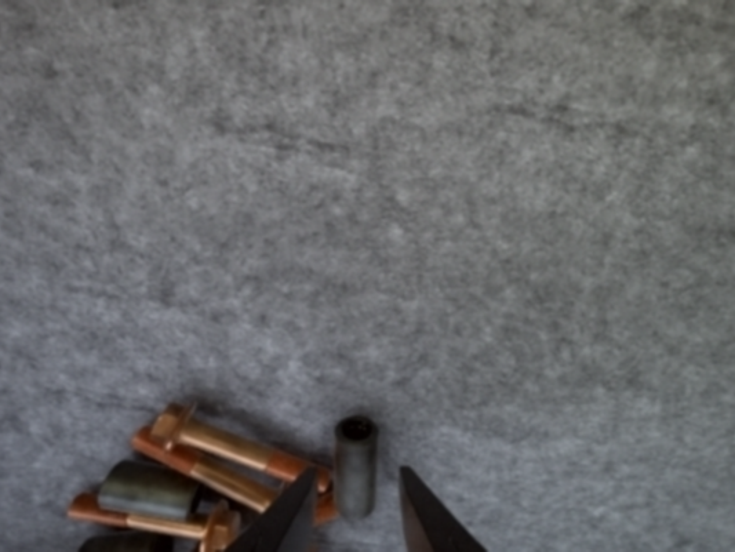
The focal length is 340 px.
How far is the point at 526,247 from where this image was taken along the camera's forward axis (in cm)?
12.8

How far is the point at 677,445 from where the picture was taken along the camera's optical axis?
5.88 inches

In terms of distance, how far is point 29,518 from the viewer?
160 mm

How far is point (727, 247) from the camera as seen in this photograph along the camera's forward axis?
0.128m

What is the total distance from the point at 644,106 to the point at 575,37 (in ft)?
0.110

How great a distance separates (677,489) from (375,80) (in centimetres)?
21.7

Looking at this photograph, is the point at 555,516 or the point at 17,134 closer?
the point at 17,134

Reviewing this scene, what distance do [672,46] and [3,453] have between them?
1.009ft

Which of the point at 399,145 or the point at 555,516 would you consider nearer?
the point at 399,145

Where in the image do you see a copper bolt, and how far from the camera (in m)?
(184, 422), 0.128 m

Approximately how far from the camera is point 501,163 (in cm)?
12.0

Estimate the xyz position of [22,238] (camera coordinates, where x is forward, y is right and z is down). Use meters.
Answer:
(0.127, -0.130, -0.014)

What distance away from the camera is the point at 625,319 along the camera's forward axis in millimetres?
135

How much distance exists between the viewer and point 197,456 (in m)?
0.142

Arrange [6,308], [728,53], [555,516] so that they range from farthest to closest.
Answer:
[555,516]
[6,308]
[728,53]

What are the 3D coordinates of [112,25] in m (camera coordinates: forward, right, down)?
(0.110, -0.083, -0.082)

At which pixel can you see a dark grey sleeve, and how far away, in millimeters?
(159, 500), 135 millimeters

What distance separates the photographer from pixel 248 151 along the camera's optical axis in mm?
119
